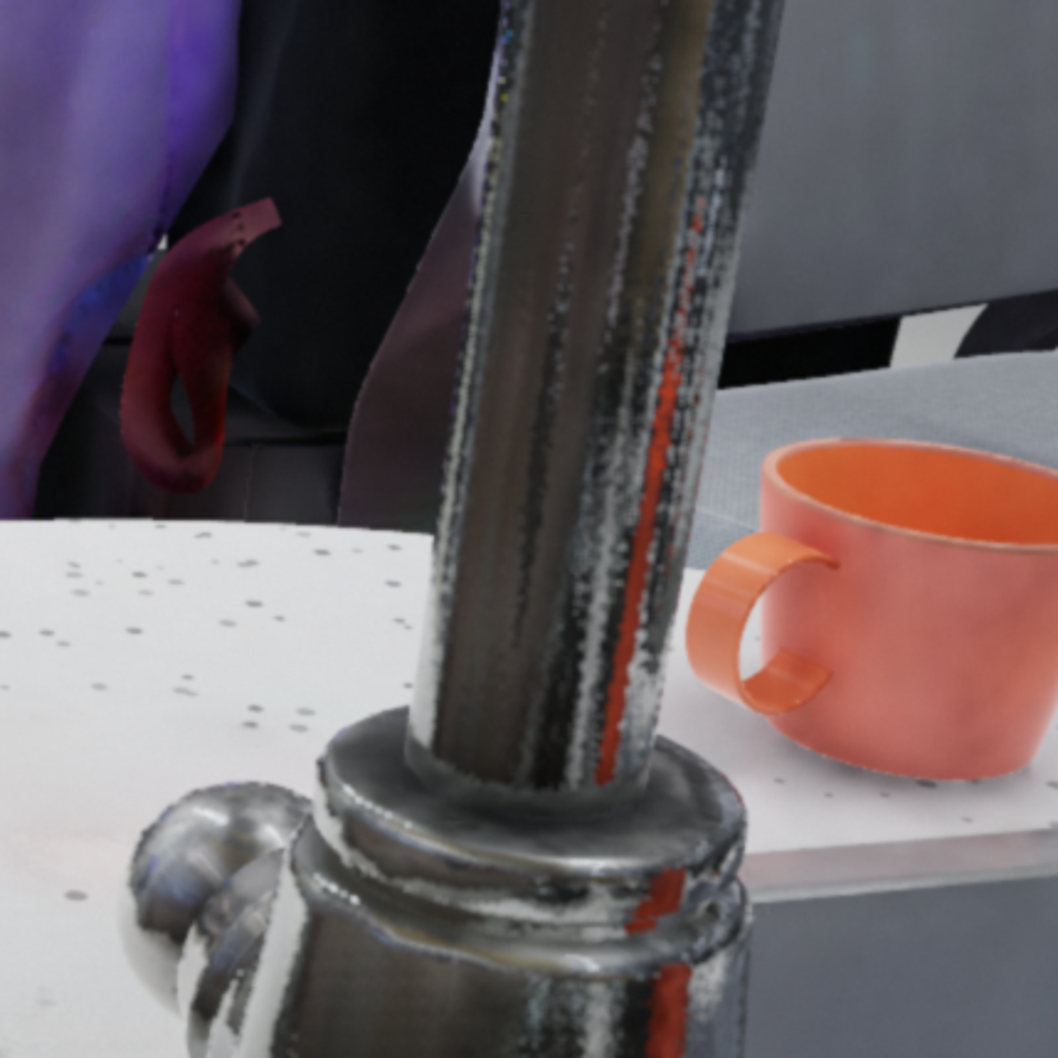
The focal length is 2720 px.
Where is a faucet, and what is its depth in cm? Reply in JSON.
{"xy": [585, 228], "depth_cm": 18.9}
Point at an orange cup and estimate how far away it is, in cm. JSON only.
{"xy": [916, 617], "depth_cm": 41.2}
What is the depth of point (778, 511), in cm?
42.5
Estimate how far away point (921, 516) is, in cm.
45.7
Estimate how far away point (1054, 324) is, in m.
1.192
